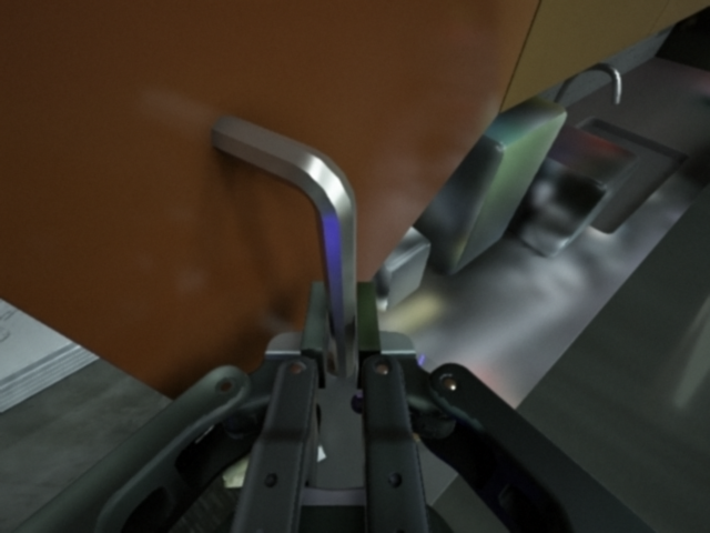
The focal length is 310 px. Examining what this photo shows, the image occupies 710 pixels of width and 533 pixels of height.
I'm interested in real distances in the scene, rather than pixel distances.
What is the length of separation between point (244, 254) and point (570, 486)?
4.07 inches

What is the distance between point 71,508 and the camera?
6.2 cm

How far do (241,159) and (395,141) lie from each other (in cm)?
11.5

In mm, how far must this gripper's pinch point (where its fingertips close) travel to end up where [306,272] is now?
26

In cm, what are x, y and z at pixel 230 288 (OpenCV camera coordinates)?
(-4.2, 0.7, 10.6)

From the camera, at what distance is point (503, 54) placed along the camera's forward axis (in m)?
0.287

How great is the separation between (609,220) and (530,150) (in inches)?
26.46

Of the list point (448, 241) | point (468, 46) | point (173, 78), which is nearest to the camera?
point (173, 78)

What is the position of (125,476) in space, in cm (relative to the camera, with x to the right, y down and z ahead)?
(-4.9, 4.5, 6.7)

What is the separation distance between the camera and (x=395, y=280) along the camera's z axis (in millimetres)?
682

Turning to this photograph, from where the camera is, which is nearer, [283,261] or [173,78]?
[173,78]

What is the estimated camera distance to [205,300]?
98 mm

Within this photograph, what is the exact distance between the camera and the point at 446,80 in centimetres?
19.2

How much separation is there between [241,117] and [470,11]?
0.564ft

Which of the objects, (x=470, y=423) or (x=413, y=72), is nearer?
(x=470, y=423)

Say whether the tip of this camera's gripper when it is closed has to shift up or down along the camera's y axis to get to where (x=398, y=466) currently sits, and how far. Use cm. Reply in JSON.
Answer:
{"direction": "down", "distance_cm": 2.7}

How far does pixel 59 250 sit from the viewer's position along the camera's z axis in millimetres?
59

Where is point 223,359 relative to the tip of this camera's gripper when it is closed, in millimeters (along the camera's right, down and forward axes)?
(-46, 22, -13)

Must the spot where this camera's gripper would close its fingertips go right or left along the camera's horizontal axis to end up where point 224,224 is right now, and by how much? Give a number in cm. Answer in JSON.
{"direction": "left", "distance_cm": 3.3}

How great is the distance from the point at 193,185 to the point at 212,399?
0.180 ft

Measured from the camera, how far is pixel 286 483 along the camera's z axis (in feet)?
0.205

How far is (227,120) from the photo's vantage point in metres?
0.073

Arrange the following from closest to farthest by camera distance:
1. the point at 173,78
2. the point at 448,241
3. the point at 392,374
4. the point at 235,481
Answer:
1. the point at 173,78
2. the point at 392,374
3. the point at 235,481
4. the point at 448,241

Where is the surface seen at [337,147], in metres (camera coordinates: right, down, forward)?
(-0.007, -0.047, 0.123)

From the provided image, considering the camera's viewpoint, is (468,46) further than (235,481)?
No

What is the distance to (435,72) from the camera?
17.2 cm

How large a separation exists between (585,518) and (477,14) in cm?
23.8
